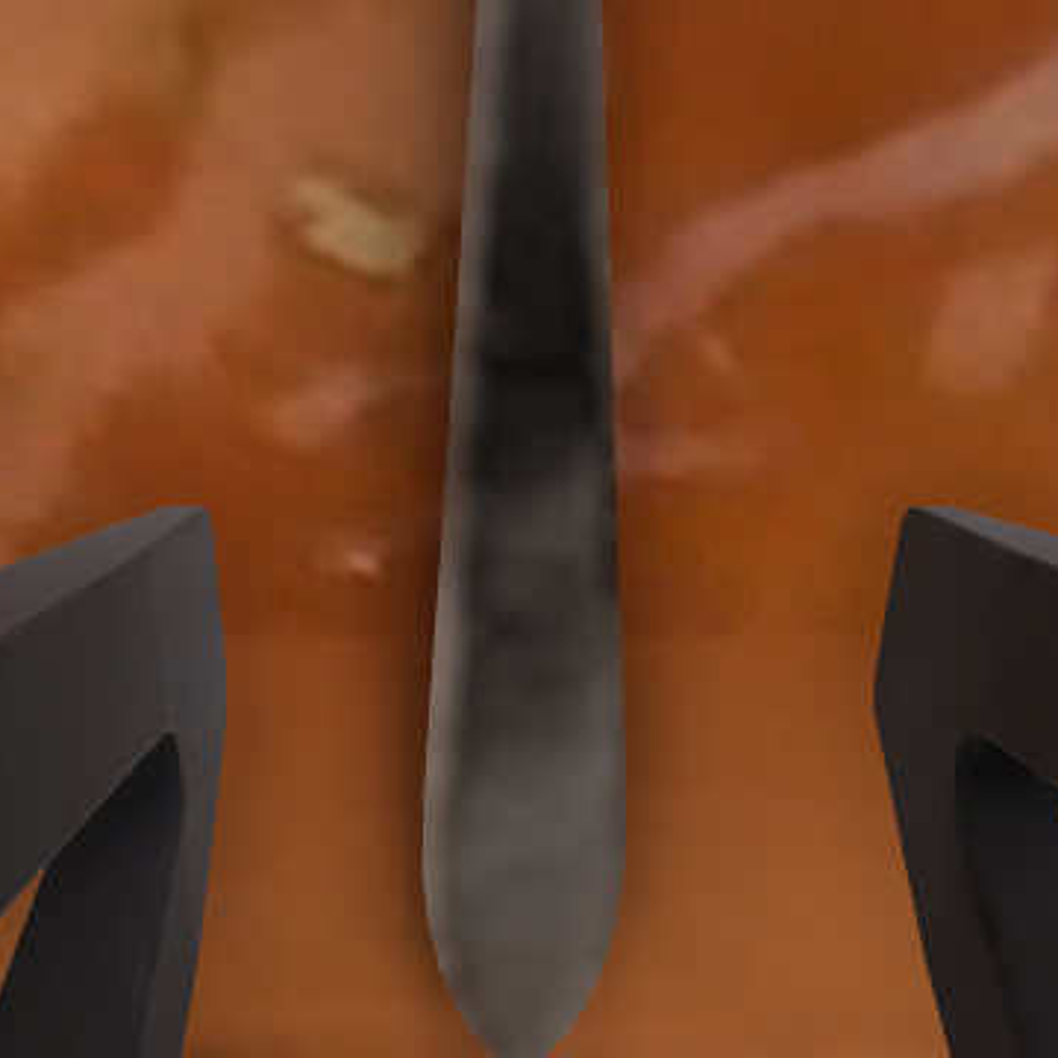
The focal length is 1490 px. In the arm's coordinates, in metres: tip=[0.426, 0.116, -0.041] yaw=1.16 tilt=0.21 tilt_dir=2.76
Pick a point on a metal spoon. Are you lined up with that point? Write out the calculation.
Metal spoon: at (521, 580)
Spot straight below the gripper: (544, 545)
Gap right in the image ≈ -0.001 m
Gap up in the image ≈ -0.003 m
Image right, in the arm's axes = (cos(yaw), sin(yaw)) = (cos(1.16), sin(1.16)) = (0.399, 0.917)
Image up, in the arm's axes = (-sin(yaw), cos(yaw)) = (-0.917, 0.399)
Move = gap right · image right + gap up · image up = -0.001 · (0.399, 0.917) + (-0.003) · (-0.917, 0.399) = (0.002, -0.002) m
Target = tip + move = (0.426, 0.116) + (0.002, -0.002) = (0.428, 0.114) m
Distance to move = √(0.002² + (-0.002)²) = 0.003 m
Lined up (within 0.02 m)? 0.003 < 0.02, so yes
